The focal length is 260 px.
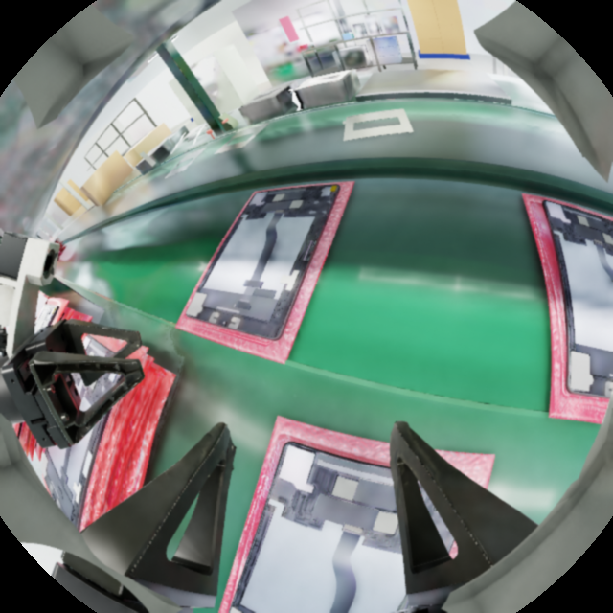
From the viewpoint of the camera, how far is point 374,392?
209 millimetres

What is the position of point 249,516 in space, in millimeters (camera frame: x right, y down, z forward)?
(-54, 198, 180)

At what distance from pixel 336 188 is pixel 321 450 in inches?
13.35

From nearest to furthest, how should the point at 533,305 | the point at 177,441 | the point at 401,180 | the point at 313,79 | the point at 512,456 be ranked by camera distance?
the point at 512,456, the point at 533,305, the point at 177,441, the point at 401,180, the point at 313,79

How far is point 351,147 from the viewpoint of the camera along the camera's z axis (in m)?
0.401

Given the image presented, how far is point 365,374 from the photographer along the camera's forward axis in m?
0.224

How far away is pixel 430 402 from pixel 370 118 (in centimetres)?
56.0

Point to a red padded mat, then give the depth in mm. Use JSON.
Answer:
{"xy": [569, 410], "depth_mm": 123}

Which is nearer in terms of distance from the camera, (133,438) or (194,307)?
(133,438)

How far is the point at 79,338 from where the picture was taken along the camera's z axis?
16.1cm

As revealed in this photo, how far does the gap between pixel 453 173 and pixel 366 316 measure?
24.7cm

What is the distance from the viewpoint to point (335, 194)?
0.343m

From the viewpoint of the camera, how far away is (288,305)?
0.277 m

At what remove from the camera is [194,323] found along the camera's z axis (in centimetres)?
32.7

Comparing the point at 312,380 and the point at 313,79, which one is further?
the point at 313,79

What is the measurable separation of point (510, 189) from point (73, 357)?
497 mm

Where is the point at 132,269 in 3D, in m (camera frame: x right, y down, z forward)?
(-0.414, -0.088, 0.509)

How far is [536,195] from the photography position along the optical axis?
0.233 meters
